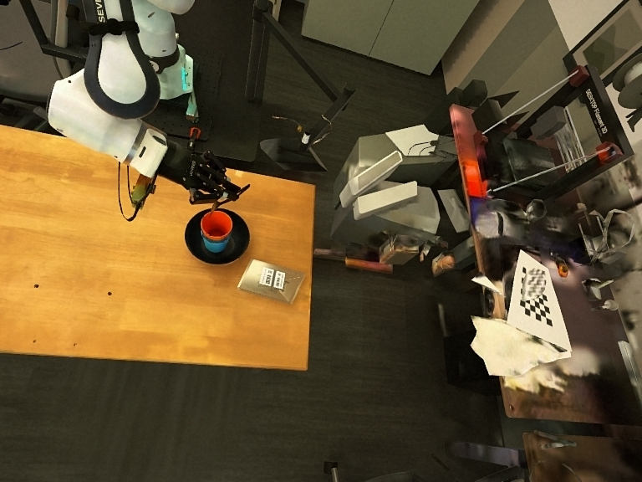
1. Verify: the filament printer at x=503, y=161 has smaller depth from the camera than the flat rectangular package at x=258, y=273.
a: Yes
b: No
b
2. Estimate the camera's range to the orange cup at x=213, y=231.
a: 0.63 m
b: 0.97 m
b
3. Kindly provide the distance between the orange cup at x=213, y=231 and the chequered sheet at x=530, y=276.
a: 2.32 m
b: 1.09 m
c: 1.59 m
b
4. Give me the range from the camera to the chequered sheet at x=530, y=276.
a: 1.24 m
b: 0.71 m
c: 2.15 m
a
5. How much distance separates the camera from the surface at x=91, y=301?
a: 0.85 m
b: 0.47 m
a
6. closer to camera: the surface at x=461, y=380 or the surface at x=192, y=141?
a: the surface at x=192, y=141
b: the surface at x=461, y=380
a
